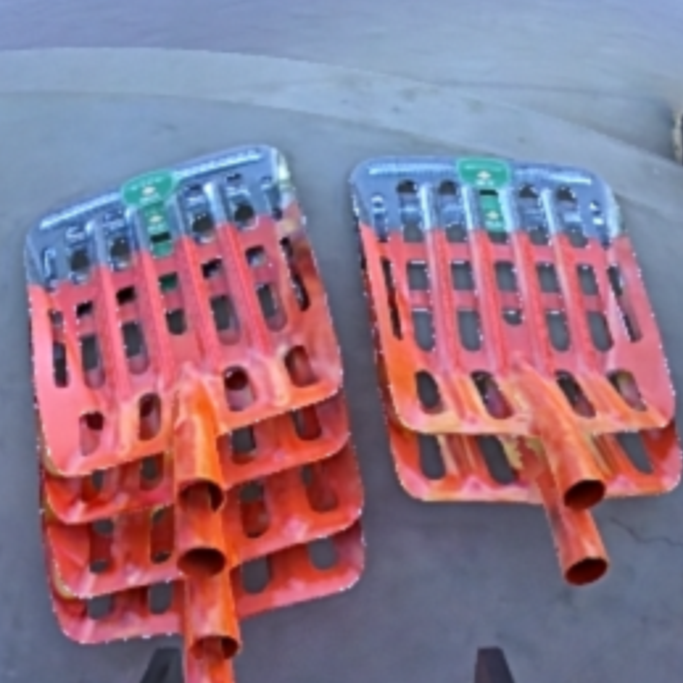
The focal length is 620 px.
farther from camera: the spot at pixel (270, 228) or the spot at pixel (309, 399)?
spot at pixel (270, 228)
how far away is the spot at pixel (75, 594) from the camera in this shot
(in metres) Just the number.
0.489
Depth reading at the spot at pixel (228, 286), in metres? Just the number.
0.662
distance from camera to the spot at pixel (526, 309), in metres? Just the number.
0.655
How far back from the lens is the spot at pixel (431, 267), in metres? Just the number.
0.676
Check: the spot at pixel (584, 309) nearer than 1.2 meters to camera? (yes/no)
Yes
